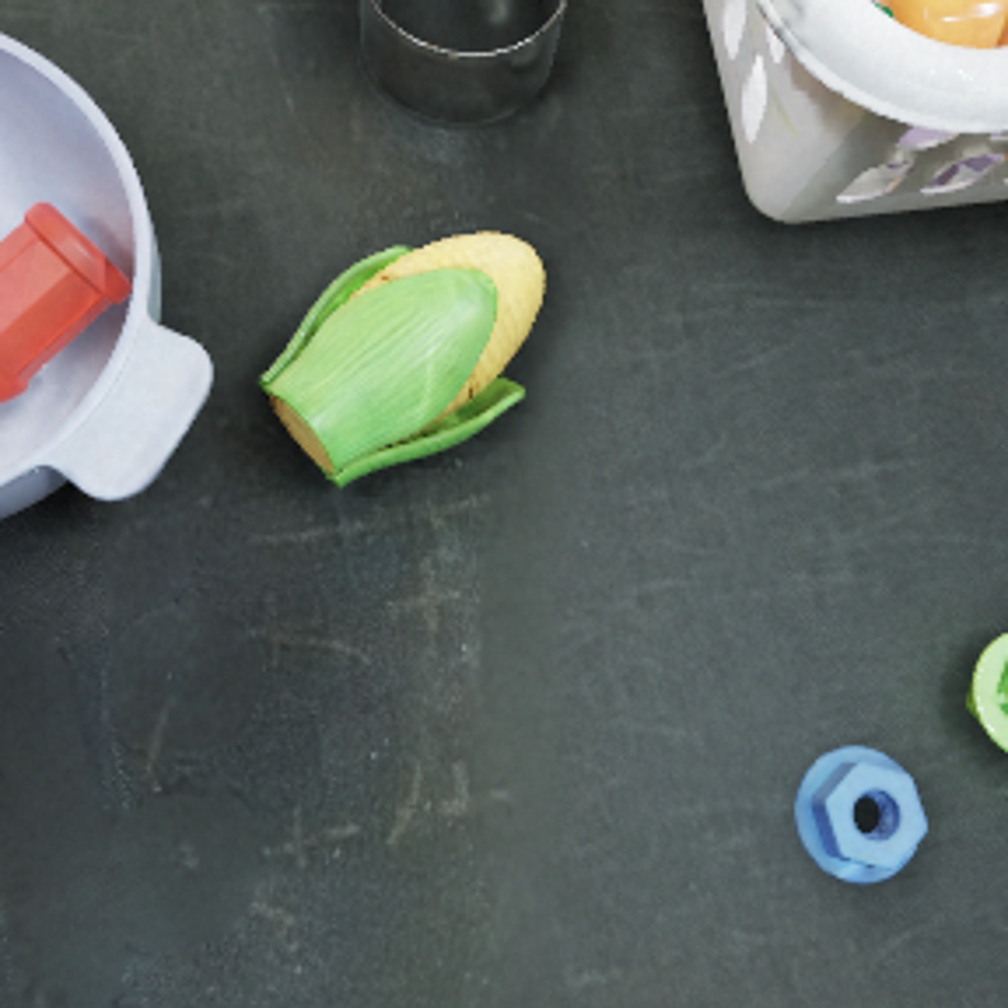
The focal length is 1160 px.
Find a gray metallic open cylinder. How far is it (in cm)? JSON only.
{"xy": [432, 89], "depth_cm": 31.6}
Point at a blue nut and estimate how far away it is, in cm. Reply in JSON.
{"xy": [813, 824], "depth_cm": 29.9}
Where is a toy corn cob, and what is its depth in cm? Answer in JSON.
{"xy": [355, 393], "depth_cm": 27.0}
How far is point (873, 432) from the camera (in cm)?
32.9
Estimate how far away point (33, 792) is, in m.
0.277
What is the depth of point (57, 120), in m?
0.281
